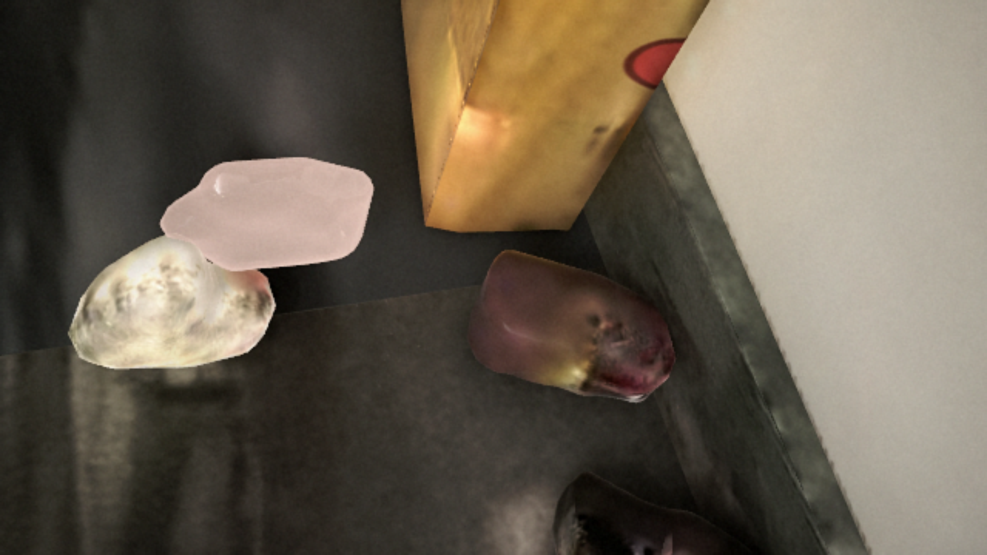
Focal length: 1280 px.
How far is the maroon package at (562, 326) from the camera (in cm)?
66.2
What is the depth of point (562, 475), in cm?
66.4
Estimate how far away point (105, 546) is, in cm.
58.8
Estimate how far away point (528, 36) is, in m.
0.595
